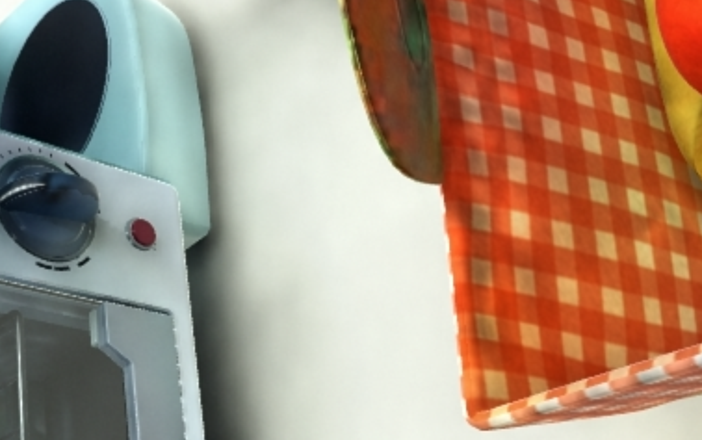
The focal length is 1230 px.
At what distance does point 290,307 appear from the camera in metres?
0.435

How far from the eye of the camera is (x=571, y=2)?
30.1 centimetres

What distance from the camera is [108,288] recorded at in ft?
1.324

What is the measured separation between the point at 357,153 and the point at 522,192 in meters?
0.168

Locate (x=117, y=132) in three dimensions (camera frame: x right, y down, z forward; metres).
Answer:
(-0.089, -0.033, 0.465)

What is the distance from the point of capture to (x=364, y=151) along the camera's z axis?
426 millimetres

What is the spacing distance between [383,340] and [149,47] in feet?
0.527

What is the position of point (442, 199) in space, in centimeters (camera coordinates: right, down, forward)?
(1.9, -0.4, 25.5)

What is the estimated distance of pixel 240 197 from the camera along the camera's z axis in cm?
47.0

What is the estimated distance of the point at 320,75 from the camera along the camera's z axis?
0.452m

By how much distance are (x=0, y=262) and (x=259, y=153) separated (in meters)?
0.124

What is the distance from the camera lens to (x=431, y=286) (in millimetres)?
389

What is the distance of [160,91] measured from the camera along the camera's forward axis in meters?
0.472

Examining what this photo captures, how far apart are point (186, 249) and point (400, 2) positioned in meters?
0.246

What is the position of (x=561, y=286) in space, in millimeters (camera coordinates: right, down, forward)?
(43, 14, 260)

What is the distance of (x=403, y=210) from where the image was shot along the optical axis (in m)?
0.406

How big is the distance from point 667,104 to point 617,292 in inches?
2.13
